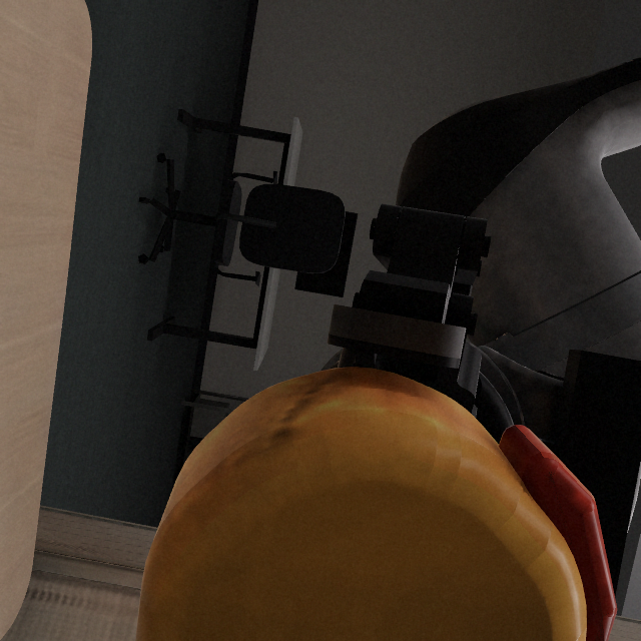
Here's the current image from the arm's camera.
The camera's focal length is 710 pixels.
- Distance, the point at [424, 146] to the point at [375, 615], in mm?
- 282 mm
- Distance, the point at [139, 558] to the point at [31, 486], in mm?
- 277 mm
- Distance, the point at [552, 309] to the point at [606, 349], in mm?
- 29 mm
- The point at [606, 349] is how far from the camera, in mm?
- 311 mm
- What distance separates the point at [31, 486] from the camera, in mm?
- 792 mm
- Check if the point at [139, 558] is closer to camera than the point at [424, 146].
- no
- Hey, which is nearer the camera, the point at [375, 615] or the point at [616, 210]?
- the point at [375, 615]
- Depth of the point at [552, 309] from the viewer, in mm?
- 316 mm
